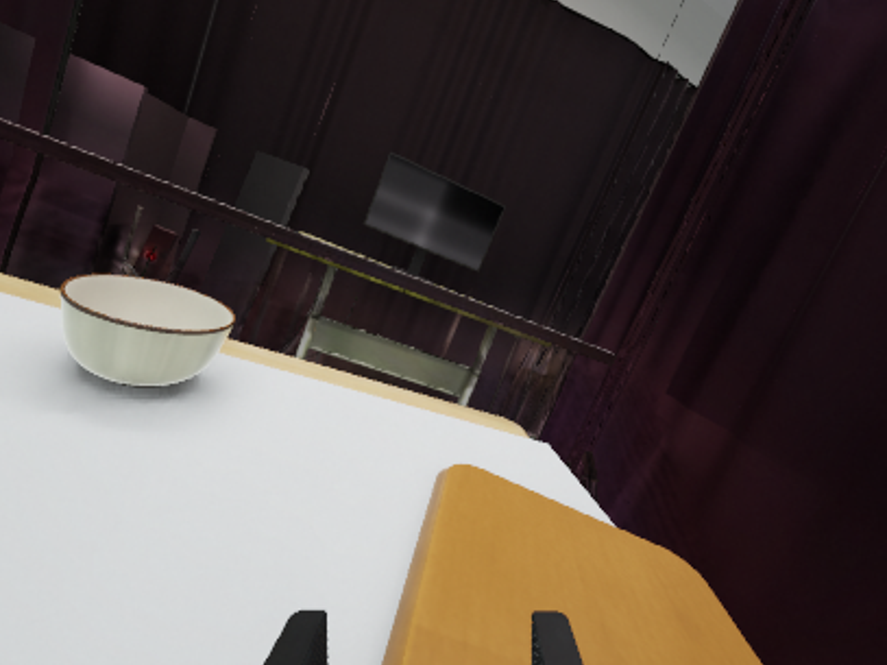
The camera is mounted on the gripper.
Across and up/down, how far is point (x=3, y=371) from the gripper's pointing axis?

Shift 31.2 cm to the left and 3.0 cm up.

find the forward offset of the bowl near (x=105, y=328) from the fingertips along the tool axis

About 19.4 cm, forward only.

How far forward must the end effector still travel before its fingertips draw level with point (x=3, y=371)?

Roughly 19.3 cm ahead of the tips.

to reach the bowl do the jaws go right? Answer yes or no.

no

